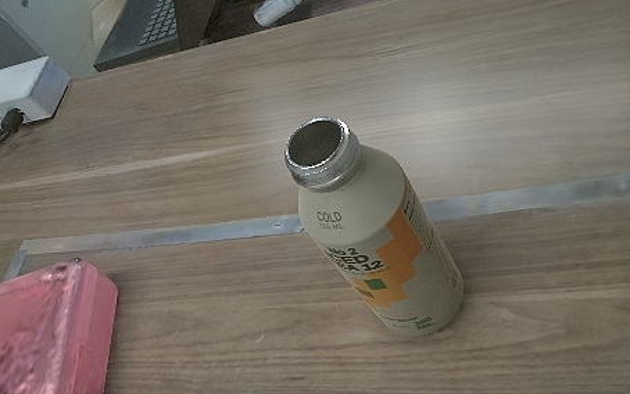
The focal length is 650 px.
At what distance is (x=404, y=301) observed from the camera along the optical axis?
1.322ft

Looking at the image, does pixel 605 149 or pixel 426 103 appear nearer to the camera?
pixel 605 149

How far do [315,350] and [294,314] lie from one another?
0.037 meters

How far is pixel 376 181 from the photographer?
1.123 ft

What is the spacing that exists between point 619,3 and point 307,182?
0.361 metres

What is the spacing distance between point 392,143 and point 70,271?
29.9 centimetres

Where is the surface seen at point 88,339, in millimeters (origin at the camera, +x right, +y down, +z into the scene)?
(-190, 119, 537)

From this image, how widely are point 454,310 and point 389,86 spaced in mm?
241

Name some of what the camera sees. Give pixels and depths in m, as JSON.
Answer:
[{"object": "pink box", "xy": [52, 393], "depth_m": 0.485}, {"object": "bottle", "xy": [378, 218], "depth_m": 0.344}]

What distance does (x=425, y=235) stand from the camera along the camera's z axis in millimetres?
380

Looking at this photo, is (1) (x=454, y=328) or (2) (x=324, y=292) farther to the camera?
(2) (x=324, y=292)

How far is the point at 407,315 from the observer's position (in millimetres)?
418

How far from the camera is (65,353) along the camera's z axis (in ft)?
1.668

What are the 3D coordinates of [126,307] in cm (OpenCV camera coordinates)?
(-17.1, 10.0, 58.3)

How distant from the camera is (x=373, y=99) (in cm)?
59.7

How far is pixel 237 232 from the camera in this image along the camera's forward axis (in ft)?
1.890

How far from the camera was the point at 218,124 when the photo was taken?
0.675 m

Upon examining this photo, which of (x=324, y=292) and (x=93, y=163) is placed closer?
(x=324, y=292)
